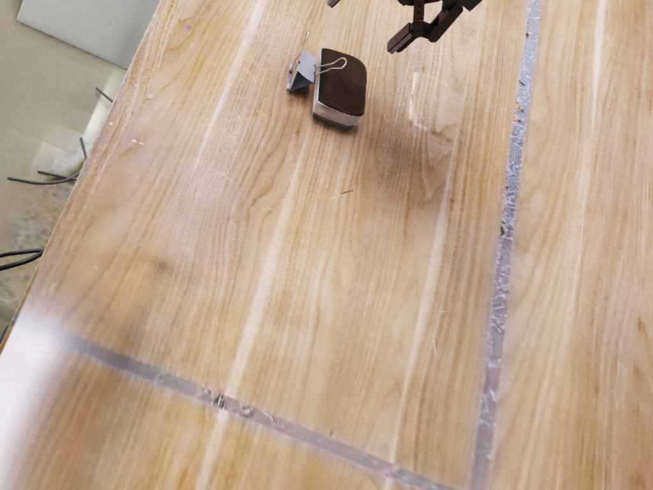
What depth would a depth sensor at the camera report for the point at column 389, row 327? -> 1.9 metres
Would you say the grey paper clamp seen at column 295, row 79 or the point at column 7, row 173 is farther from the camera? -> the point at column 7, row 173
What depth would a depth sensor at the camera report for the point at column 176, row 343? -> 1.8 metres
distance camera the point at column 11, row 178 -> 3.2 metres
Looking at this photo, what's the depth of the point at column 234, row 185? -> 2.0 metres
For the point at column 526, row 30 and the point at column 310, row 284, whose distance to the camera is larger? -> the point at column 526, row 30
